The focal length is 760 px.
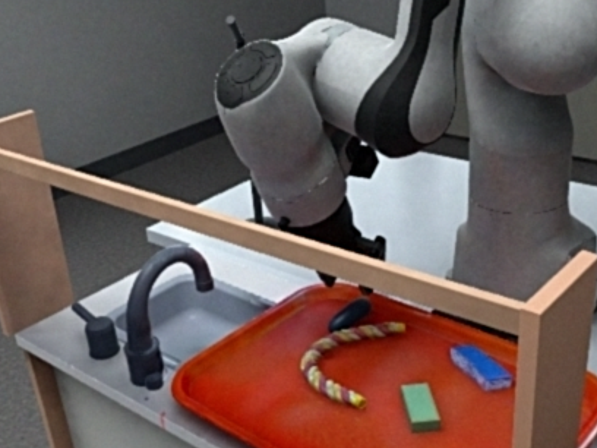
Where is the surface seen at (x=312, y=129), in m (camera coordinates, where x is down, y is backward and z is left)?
(-0.087, -0.708, -0.013)

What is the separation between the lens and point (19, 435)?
1946 millimetres

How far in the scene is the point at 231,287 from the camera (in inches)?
41.66

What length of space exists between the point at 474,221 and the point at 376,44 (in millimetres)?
278

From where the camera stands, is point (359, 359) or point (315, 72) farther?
point (359, 359)

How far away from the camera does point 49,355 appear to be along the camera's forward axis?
94.9 centimetres

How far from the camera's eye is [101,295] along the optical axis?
107.3 cm

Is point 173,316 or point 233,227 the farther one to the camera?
point 173,316

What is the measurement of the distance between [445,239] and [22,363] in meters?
1.552

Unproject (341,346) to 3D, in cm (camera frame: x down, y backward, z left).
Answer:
(14.6, -90.5, -5.1)

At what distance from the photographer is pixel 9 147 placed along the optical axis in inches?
36.61

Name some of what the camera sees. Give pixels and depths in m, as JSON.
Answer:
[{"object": "tap handle", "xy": [97, 336], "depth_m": 0.911}, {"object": "green block", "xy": [425, 413], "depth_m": 0.762}, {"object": "blue sponge", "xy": [476, 359], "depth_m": 0.838}]

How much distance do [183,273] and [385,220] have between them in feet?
1.126

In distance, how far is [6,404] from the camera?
6.783ft

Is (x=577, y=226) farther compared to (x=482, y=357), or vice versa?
(x=577, y=226)

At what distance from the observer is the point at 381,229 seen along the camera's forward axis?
1.212 m

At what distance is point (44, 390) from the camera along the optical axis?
1.034m

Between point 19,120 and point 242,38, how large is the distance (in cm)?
33.8
